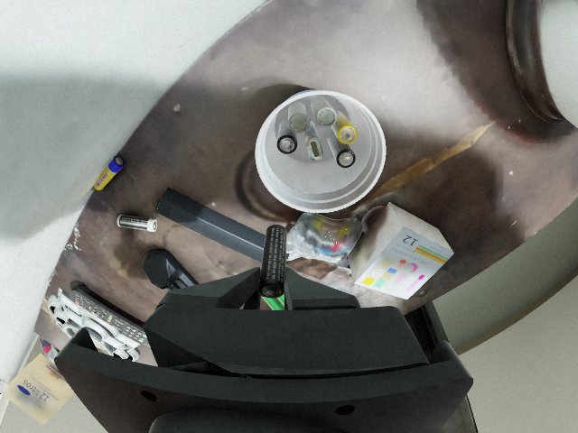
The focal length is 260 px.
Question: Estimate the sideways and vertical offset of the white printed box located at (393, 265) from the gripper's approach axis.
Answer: right: 0.114 m, down: 0.045 m

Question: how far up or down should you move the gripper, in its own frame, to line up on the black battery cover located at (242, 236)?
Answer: down: 0.024 m

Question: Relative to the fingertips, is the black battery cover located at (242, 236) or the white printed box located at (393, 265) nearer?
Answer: the black battery cover

